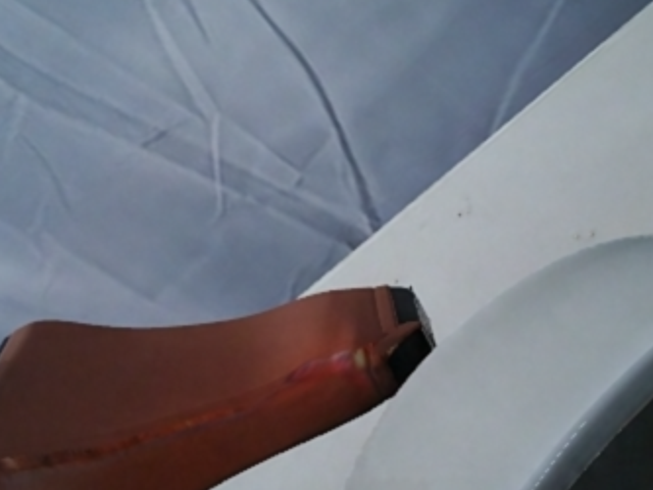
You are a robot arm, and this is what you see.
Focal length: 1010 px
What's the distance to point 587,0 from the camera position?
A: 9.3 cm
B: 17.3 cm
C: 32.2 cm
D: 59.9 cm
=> D
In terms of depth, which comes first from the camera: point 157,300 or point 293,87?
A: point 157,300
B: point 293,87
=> B
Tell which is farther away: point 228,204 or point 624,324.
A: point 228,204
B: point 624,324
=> A
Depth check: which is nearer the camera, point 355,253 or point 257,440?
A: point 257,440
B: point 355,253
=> A
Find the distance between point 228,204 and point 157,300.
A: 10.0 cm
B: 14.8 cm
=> A
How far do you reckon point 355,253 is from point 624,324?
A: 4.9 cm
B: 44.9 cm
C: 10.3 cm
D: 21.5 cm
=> B
